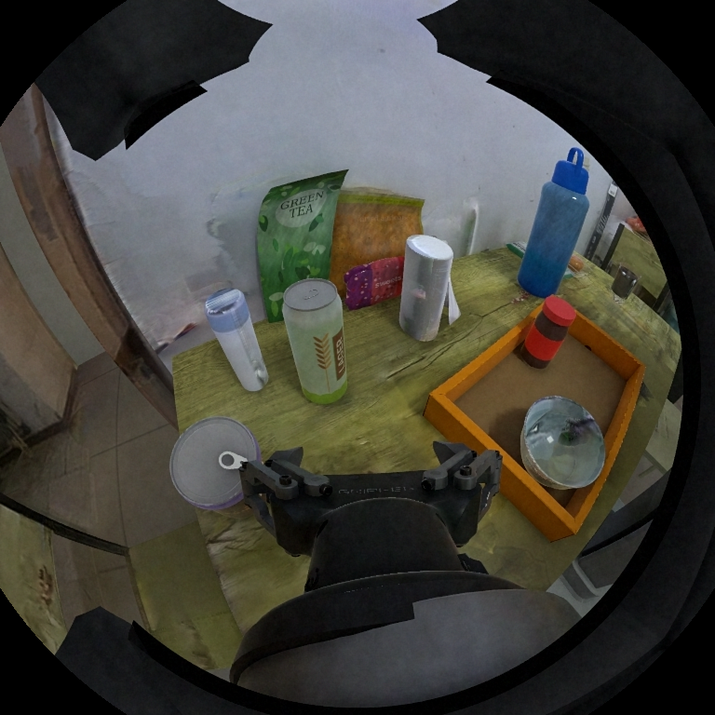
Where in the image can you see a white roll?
[422, 258]

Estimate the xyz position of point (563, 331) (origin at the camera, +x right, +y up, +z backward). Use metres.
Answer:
(0.306, 0.038, -0.359)

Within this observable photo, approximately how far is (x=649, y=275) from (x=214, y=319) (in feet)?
4.844

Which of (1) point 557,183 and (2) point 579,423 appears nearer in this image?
(2) point 579,423

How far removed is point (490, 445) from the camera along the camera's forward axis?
29.1cm

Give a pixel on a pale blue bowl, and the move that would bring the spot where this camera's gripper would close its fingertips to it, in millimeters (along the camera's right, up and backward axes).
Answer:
(556, 453), offset (256, -59, -83)

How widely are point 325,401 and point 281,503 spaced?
0.904ft

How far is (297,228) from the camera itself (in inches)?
15.90

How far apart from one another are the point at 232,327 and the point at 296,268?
7.00 inches

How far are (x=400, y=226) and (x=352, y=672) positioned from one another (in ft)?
1.853

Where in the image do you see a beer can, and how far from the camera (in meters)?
[303, 315], 0.278 meters

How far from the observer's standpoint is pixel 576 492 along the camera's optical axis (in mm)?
277

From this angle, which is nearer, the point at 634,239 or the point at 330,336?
the point at 330,336

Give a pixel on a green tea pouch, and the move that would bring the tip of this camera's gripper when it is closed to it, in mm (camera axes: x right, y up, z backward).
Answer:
[288, 218], offset (-110, 272, -158)

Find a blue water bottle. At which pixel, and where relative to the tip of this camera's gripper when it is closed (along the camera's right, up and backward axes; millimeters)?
[553,257], offset (391, 273, -251)

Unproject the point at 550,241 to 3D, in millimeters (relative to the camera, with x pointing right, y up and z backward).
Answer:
(385, 231, -464)

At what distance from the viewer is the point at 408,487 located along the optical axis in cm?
11.9

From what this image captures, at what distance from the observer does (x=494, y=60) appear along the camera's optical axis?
0.008 m

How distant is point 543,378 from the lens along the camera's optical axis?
41.0 centimetres

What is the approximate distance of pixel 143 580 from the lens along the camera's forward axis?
0.410m

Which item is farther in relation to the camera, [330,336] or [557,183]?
[557,183]

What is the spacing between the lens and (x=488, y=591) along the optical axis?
3.1cm
